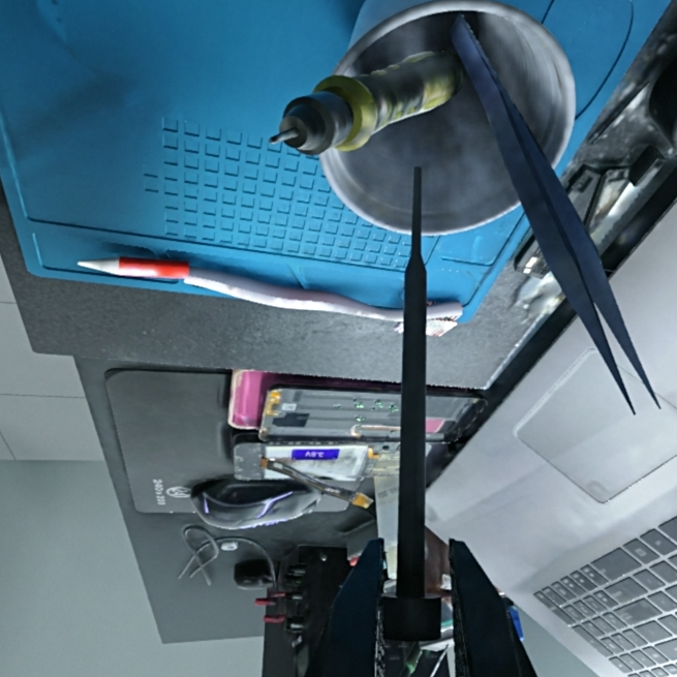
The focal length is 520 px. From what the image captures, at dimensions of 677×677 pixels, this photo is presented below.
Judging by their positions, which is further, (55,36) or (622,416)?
(622,416)

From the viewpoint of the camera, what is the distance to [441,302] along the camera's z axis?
0.293m

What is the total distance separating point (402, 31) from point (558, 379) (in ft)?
0.766

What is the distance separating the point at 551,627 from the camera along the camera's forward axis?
0.475 m

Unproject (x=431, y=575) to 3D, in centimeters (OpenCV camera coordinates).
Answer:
(9.4, 22.6, 52.1)

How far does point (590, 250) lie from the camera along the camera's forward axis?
122 mm

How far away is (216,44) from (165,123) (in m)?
0.040

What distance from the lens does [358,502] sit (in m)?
0.454

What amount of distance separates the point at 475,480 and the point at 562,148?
34.2 cm

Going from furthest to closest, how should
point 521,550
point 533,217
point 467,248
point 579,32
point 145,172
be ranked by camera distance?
point 521,550 → point 467,248 → point 145,172 → point 579,32 → point 533,217

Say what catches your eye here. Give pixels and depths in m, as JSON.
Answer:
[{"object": "yellow black screwdriver", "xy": [335, 121], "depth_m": 0.090}]

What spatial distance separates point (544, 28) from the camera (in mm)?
107

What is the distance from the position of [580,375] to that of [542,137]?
206 mm

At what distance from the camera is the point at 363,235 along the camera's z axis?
0.251 m

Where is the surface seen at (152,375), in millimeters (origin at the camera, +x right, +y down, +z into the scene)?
(-122, 22, 371)

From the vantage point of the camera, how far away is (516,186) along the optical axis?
134 mm

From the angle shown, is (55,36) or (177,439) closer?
(55,36)

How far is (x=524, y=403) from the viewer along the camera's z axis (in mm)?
347
